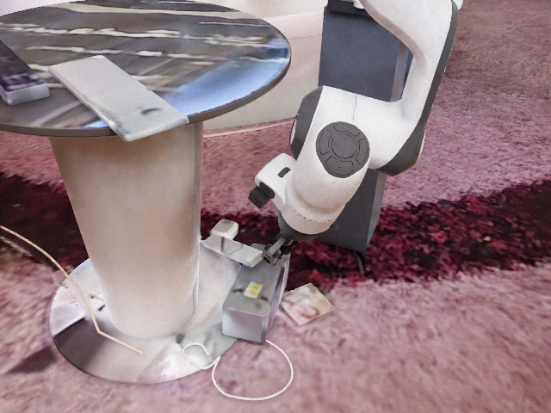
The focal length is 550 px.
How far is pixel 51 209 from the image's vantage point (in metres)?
1.320

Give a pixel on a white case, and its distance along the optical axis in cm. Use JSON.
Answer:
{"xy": [108, 88], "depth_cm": 65.3}

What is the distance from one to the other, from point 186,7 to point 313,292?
58.9 centimetres

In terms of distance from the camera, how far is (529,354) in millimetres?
1008

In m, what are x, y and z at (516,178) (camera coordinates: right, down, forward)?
(0.662, -0.077, 1.504)

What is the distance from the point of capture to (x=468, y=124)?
1764mm

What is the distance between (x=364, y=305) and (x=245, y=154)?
63.7cm

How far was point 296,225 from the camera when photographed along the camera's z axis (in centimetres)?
78.9

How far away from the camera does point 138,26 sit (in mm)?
861

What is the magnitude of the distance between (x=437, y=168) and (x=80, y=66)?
1.092 m

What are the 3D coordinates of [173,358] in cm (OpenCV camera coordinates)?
(-17.8, 26.6, 95.9)

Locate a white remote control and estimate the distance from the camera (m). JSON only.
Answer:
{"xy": [251, 256], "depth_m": 1.041}

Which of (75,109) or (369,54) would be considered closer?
(75,109)

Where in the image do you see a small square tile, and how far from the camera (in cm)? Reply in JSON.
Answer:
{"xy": [302, 305], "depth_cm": 107.7}

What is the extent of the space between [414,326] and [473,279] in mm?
206

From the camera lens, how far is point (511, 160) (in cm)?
158.4

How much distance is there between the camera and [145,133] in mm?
572

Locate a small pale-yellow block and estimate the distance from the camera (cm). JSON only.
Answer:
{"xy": [251, 287], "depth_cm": 100.4}

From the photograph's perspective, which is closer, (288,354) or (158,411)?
(158,411)

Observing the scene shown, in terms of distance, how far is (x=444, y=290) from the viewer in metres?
1.137

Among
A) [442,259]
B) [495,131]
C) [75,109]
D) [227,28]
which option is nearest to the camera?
[75,109]
